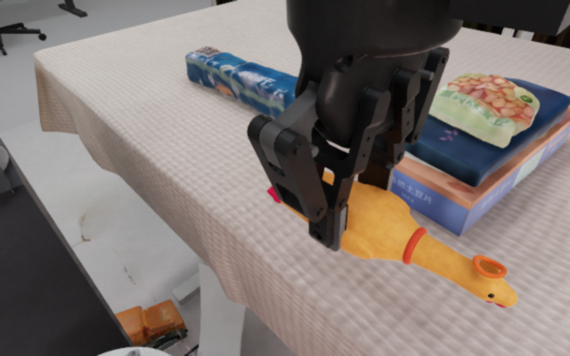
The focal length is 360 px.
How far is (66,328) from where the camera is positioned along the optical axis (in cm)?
46.9

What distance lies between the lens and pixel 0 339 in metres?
0.413

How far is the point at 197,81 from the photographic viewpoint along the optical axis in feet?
1.654

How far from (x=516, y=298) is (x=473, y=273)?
22 millimetres

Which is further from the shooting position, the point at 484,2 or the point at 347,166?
the point at 347,166

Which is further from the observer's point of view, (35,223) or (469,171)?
(35,223)

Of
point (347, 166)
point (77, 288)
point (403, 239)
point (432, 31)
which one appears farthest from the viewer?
point (77, 288)

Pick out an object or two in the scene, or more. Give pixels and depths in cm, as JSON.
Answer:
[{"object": "long blue snack package", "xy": [223, 75], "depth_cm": 45.5}, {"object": "green snack bag", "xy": [508, 113], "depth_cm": 28.1}, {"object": "orange rubber chicken", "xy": [387, 237], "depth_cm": 20.3}]

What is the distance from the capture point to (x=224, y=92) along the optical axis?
1.561 ft

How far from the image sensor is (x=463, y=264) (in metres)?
0.188

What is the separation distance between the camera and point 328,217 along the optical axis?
197mm

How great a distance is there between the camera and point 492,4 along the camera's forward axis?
8.4 centimetres

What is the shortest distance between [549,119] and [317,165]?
0.243 metres

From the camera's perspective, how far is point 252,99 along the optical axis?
43.2cm

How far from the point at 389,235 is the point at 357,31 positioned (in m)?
0.119

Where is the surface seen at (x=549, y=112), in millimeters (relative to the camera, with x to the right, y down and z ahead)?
(232, -58, 313)

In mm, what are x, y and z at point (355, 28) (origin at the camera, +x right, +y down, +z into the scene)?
(25, -54, 127)

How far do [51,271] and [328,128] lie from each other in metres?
0.411
